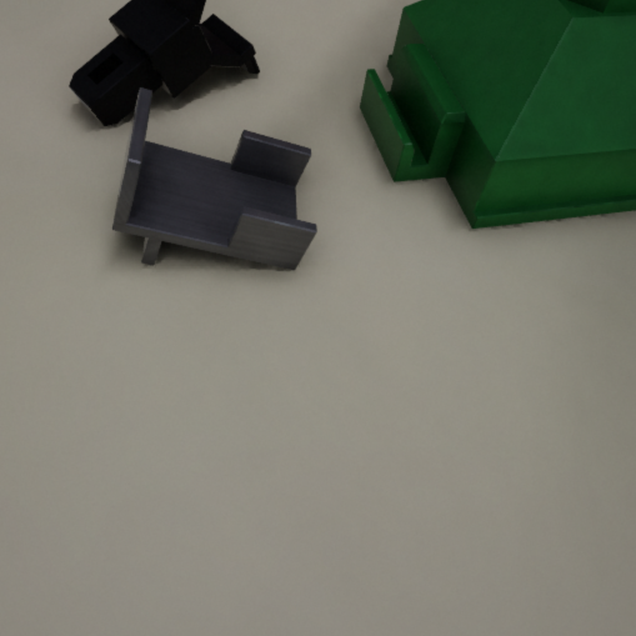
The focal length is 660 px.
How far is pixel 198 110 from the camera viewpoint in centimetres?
17.2

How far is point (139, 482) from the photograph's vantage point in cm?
11.2

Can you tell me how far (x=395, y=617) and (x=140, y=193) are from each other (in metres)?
0.093

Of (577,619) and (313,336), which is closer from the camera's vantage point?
(577,619)

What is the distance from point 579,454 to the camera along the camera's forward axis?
12.5 cm

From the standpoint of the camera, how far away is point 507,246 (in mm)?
156

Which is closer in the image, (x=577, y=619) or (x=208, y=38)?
(x=577, y=619)

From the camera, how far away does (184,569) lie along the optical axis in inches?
4.11

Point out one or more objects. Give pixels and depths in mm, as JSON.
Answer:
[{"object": "black connector", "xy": [136, 61], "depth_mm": 157}, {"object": "hopper", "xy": [580, 135], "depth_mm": 147}, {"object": "chute", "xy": [263, 194], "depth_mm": 149}]

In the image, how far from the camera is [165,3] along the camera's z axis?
15.8cm

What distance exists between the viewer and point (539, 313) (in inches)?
5.71

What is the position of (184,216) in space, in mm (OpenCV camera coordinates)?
(-28, -21, 136)

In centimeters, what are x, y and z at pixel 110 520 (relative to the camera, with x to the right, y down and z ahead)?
(-3.4, 3.3, 10.7)

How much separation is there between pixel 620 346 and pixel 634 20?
2.77 inches

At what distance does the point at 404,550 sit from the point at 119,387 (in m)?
0.058

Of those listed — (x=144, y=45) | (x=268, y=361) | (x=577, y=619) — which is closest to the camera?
(x=577, y=619)

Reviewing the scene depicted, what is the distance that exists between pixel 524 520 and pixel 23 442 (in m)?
0.088

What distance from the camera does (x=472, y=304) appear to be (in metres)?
0.144
